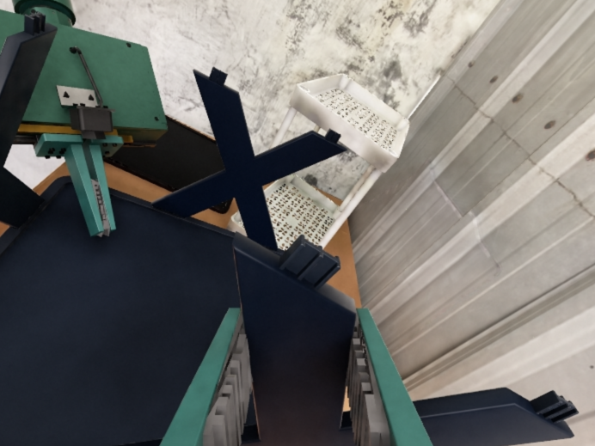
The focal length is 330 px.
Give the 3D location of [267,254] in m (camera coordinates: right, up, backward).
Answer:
(-0.008, -0.008, -0.084)

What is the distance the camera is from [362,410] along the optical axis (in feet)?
0.252

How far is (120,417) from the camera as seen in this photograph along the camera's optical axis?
21.9 cm

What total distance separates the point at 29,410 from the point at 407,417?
0.791ft

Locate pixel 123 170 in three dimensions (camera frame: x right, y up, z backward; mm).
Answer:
(-326, 98, -622)

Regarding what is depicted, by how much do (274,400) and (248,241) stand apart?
6.5 cm

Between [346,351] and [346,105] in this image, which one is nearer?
[346,351]

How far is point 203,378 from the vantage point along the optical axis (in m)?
0.078

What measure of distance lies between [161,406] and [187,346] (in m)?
0.049

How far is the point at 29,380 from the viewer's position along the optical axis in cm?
21.0

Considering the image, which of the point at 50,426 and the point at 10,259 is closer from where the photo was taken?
the point at 50,426

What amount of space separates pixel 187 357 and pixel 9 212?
17.1 cm

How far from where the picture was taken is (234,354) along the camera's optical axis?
3.41 inches

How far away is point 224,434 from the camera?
7.0 centimetres

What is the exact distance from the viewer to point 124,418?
219 mm

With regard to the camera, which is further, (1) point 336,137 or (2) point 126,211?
(2) point 126,211

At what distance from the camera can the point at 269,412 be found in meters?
0.117
